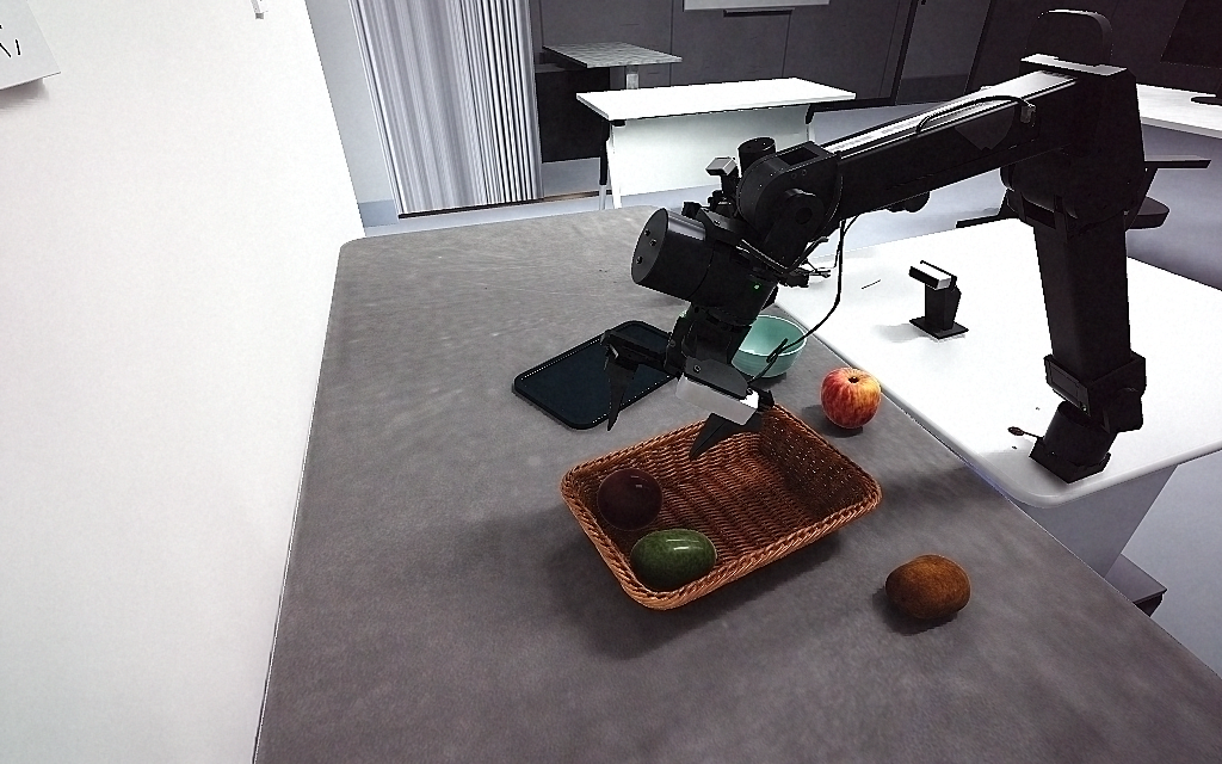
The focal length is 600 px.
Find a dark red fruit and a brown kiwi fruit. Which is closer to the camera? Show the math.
Dark red fruit: pixel (628, 506), depth ≈ 60.5 cm
Brown kiwi fruit: pixel (933, 581), depth ≈ 54.3 cm
Depths: 54.3 < 60.5
Closer: brown kiwi fruit
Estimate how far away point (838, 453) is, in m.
0.66
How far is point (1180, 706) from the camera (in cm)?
49.4
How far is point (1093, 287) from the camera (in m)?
0.54
